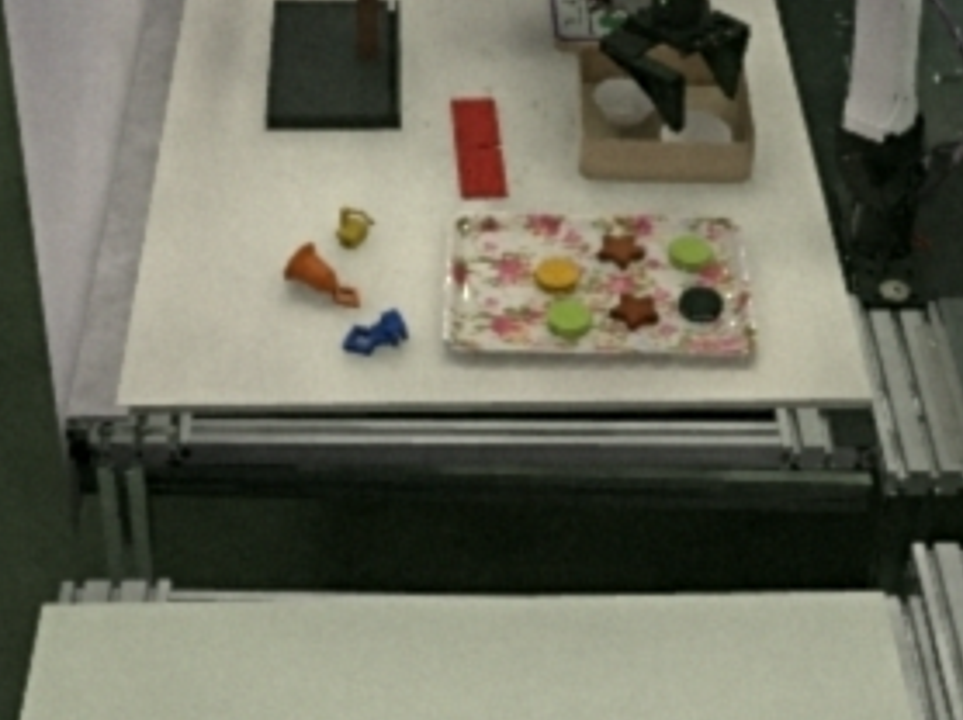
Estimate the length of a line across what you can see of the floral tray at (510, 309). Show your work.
True size ≈ 30.4 cm
Edge pixels: (444, 281), (751, 286)
Size in pixels = √((751 - 444)² + (286 - 281)²) = 307 px
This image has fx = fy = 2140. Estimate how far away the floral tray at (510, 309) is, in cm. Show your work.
Depth = focal length · true size / size in pixels = 2140 · 30.4 / 307 = 211.9 cm
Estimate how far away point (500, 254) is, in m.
2.16
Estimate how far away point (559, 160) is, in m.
2.30
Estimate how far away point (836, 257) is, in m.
2.19
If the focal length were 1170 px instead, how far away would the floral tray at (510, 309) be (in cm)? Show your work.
Depth = focal length · true size / size in pixels = 1170 · 30.4 / 307 = 115.9 cm
